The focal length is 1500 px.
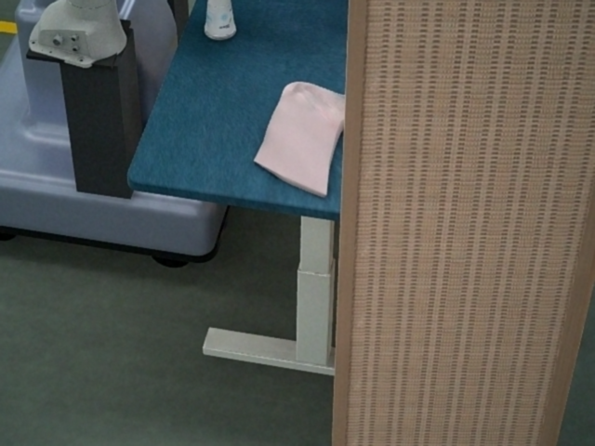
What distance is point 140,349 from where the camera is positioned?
3822 mm

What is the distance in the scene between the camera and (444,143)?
269.5cm

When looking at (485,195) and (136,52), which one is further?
(136,52)

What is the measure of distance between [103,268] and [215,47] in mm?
815

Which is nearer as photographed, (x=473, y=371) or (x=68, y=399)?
(x=473, y=371)

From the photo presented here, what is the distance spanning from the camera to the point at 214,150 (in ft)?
10.66

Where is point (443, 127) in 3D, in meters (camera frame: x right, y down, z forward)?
(0.261, -0.170, 2.667)

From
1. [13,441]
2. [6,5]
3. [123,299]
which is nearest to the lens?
[13,441]

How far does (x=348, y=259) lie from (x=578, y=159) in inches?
19.25

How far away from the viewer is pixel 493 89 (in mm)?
2602

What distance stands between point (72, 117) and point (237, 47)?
44.1 centimetres

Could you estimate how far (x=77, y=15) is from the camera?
337.2 centimetres

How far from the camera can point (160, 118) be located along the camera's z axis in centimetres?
331.7

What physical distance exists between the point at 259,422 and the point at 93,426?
0.41 m

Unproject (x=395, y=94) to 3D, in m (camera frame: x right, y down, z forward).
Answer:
(0.171, -0.224, 2.607)

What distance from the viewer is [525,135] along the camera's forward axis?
268.3 cm

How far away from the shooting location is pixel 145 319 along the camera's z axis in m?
3.89
